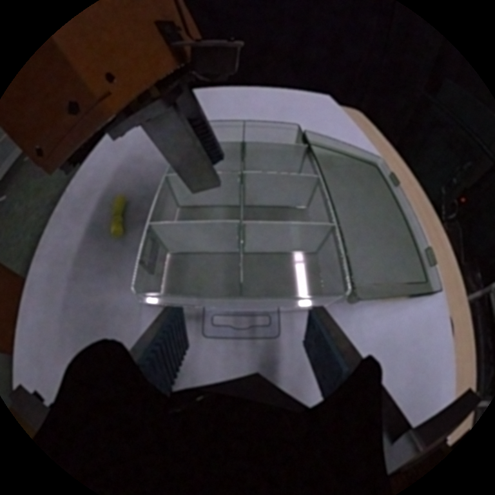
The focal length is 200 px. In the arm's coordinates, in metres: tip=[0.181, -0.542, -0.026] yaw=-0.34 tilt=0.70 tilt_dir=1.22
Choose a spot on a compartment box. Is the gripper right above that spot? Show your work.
Compartment box: at (358, 258)
Where the gripper would land: (244, 332)
Offset right in the image ≈ 0.085 m
Offset up in the image ≈ 0.049 m
Image right, in the arm's axes = (cos(yaw), sin(yaw)) = (cos(-0.34), sin(-0.34)) = (0.943, -0.333)
Image up, in the arm's axes = (-sin(yaw), cos(yaw)) = (0.333, 0.943)
Move = offset right × image right + offset up × image up = 0.085 × (0.943, -0.333) + 0.049 × (0.333, 0.943) = (0.096, 0.018) m
Goal = tip + move = (0.181, -0.542) + (0.096, 0.018) = (0.277, -0.524) m
Distance to move = √(0.096² + 0.018²) = 0.098 m
Lined up (within 0.02 m)? 0.098 ≥ 0.02, so no
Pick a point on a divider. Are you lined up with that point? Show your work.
Divider: at (296, 234)
Where the gripper would land: (244, 332)
Offset right in the image ≈ 0.036 m
Offset up in the image ≈ 0.065 m
Image right, in the arm's axes = (cos(yaw), sin(yaw)) = (cos(-0.34), sin(-0.34)) = (0.943, -0.333)
Image up, in the arm's axes = (-sin(yaw), cos(yaw)) = (0.333, 0.943)
Move = offset right × image right + offset up × image up = 0.036 × (0.943, -0.333) + 0.065 × (0.333, 0.943) = (0.056, 0.049) m
Goal = tip + move = (0.181, -0.542) + (0.056, 0.049) = (0.237, -0.493) m
Distance to move = √(0.056² + 0.049²) = 0.074 m
Lined up (within 0.02 m)? 0.074 ≥ 0.02, so no
